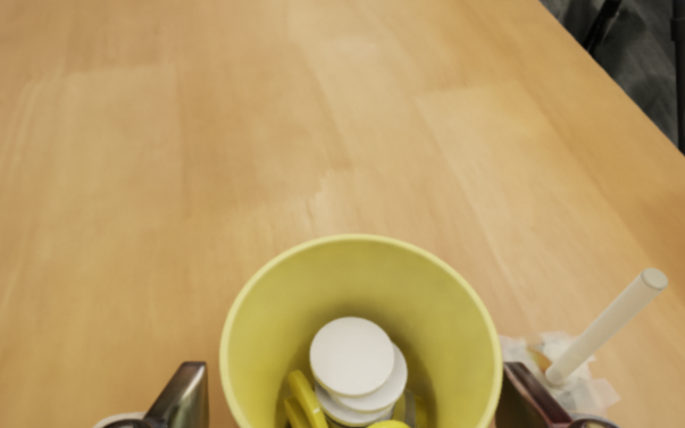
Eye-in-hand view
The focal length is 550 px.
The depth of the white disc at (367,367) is 0.180 metres.
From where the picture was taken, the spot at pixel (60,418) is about 0.217 metres away.
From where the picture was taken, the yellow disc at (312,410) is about 0.180 metres away.
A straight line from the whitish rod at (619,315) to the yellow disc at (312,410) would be 0.104 metres long.
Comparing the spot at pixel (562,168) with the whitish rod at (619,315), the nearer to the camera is the whitish rod at (619,315).
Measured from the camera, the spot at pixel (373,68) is 0.385 metres away.
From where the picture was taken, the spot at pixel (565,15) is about 1.687 metres away.
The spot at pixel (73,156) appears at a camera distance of 0.318 metres.
